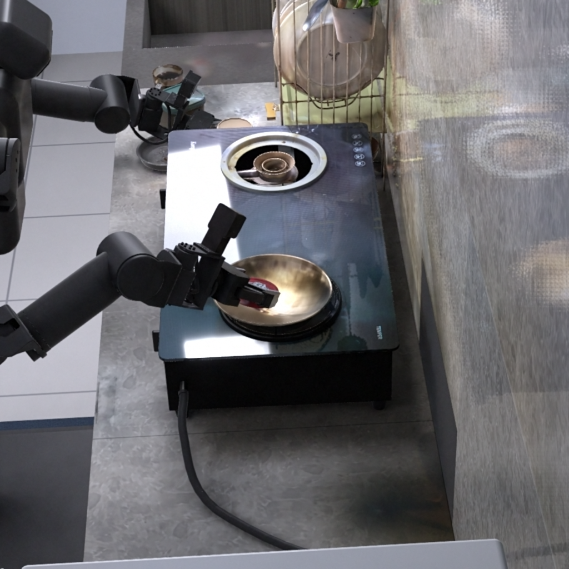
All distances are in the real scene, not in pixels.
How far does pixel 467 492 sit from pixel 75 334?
2027 millimetres

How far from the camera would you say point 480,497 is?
2.101m

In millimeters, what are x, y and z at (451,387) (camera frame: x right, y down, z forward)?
(262, 162, 2361)

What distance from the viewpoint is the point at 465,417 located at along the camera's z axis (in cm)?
221.8

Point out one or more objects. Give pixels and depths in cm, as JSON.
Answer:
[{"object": "hose", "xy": [242, 526], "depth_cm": 243.5}, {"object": "silver burner ring", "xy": [318, 158], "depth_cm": 300.9}, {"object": "wire dish rack", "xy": [270, 110], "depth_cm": 321.0}]

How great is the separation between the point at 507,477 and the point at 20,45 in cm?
114.2

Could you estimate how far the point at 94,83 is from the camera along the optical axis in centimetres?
324.9

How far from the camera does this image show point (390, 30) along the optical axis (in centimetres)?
303.2

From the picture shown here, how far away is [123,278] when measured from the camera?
230.0cm

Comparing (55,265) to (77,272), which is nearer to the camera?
(77,272)

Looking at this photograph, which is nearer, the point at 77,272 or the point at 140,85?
the point at 77,272

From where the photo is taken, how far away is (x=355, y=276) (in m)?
2.701

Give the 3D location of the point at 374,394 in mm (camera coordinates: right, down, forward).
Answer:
(157, 191, 2624)

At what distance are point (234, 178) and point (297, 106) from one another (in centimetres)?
26.6

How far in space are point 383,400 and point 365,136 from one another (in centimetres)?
66.3

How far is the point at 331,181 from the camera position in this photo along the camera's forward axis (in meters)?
2.940

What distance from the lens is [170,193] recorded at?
2.925 m

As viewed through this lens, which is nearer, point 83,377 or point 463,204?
point 463,204
